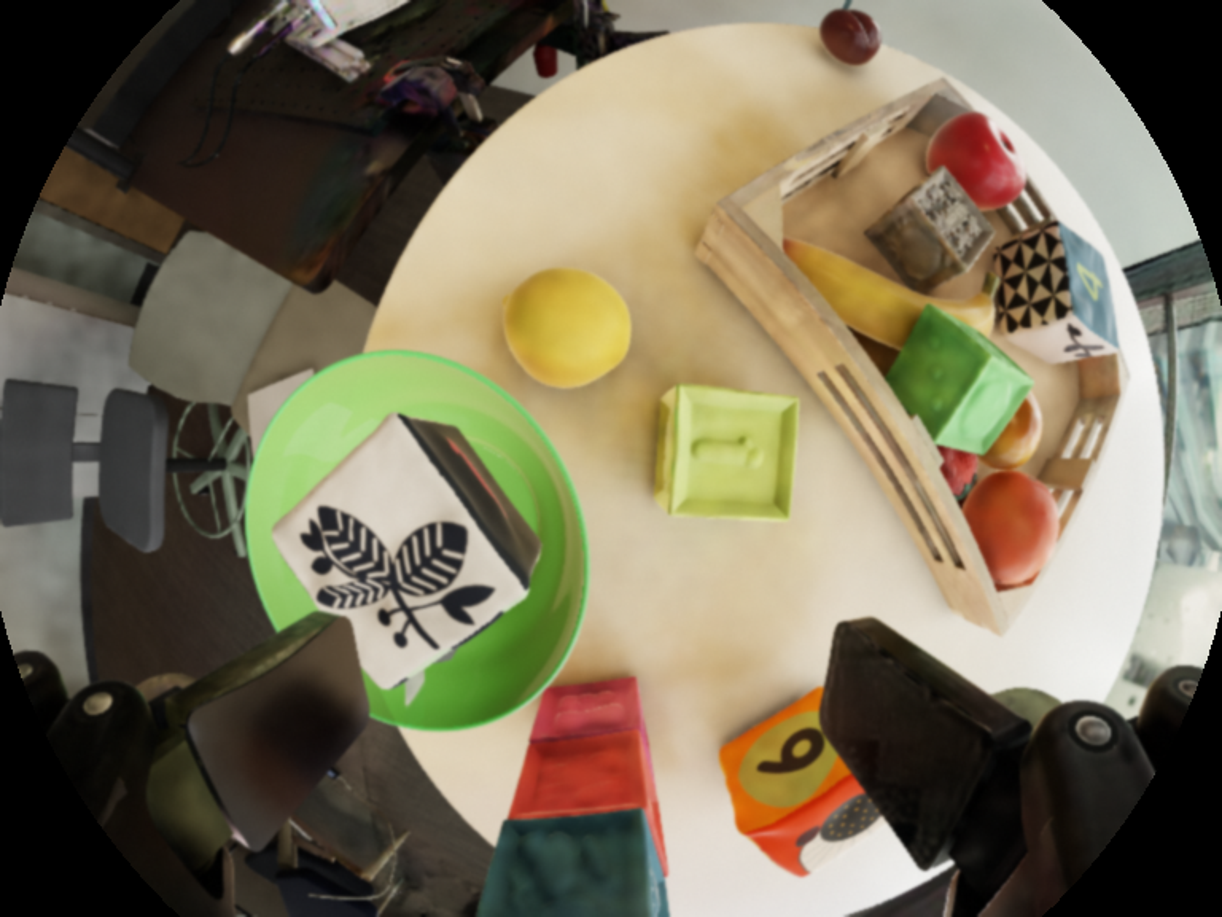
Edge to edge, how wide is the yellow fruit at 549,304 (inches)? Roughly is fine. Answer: About 2 inches.
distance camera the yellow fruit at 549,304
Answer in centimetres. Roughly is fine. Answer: About 17 centimetres.
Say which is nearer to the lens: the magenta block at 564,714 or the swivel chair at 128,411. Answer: The magenta block.
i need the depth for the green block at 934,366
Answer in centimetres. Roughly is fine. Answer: About 17 centimetres.
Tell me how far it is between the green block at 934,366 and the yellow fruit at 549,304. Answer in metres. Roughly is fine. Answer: About 0.19 metres.
